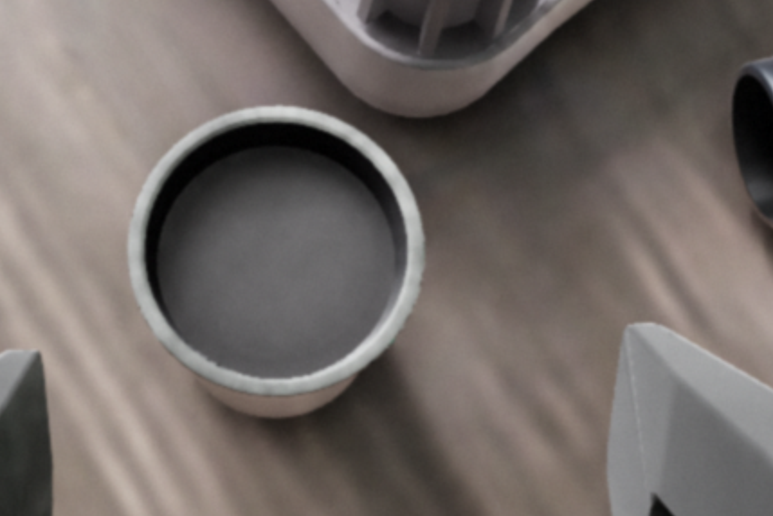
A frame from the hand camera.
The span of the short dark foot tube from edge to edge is 0.028 m.
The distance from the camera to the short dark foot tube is 0.162 m.
